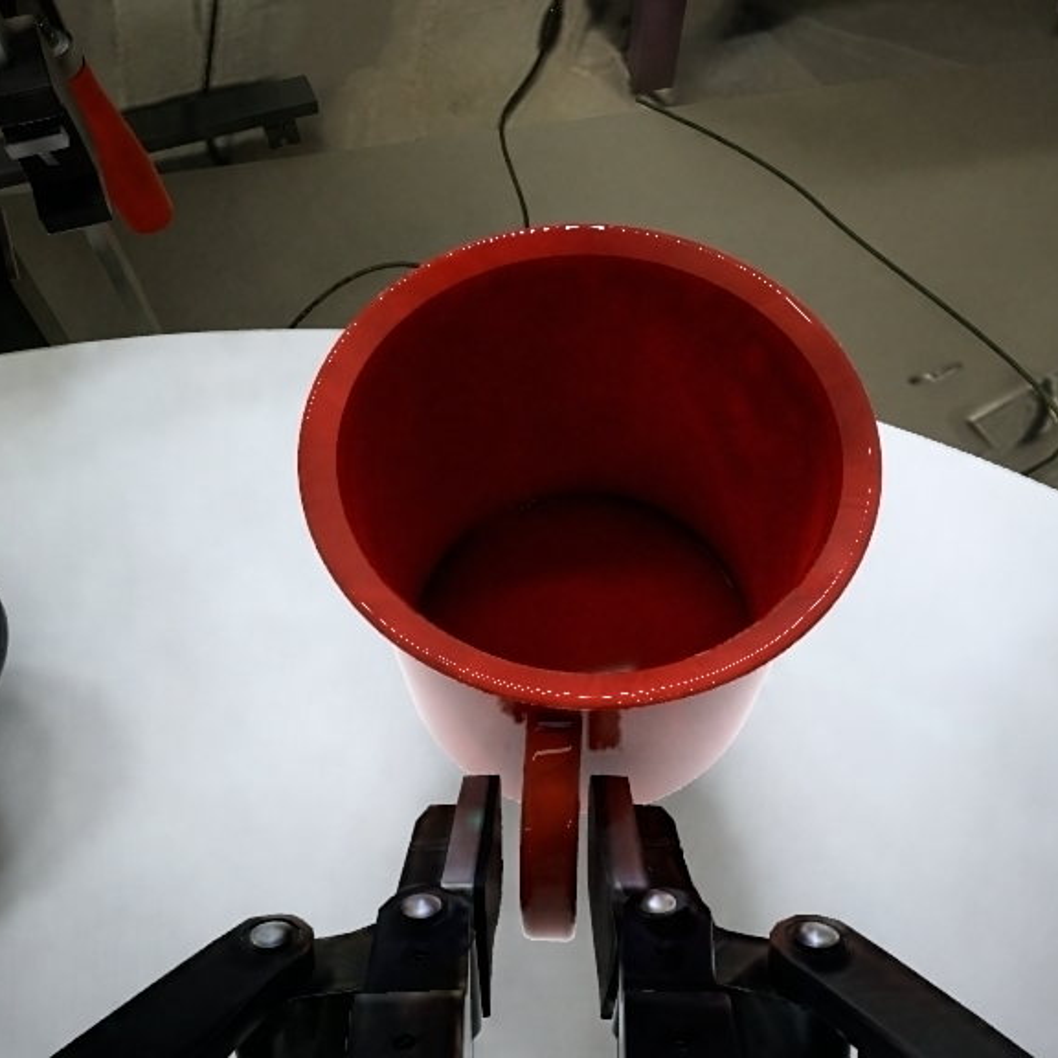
**Question:** The red mug: how wide? A rough figure will do. Tell me briefly.
**Answer:** Around 9 centimeters across.

